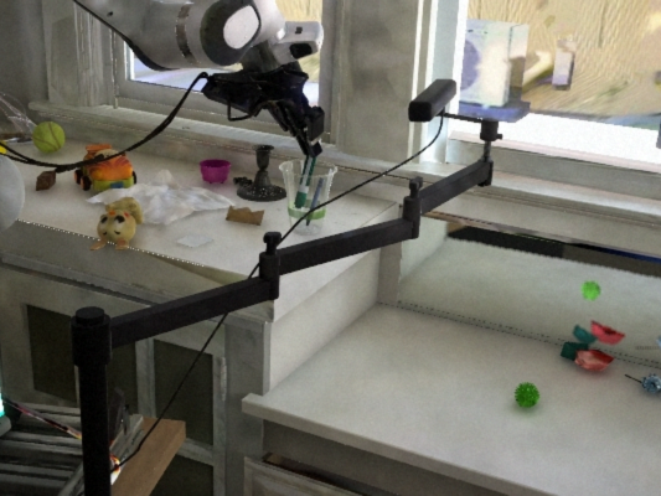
(1) Is the separation between the yellow toy @ (108, 230) and the camera under 3 m?
[A] Yes [B] No
Solution: [A]
(2) Camera-to-clear plastic bag @ (13, 119) range?
[A] 1.88 m [B] 0.99 m
Solution: [A]
(3) Distance of the dark metal candle holder @ (264, 181) from camera < 0.7 m?
[A] Yes [B] No
Solution: [B]
(4) What depth would a depth sensor at the camera report for the white crumpled cloth @ (164, 206)?
[A] 0.36 m [B] 0.59 m [C] 0.96 m [D] 1.58 m
Solution: [D]
(5) Give the depth of the surface at (243, 485) relative to the camera.
[A] 1.44 m [B] 2.66 m [C] 0.78 m
Solution: [A]
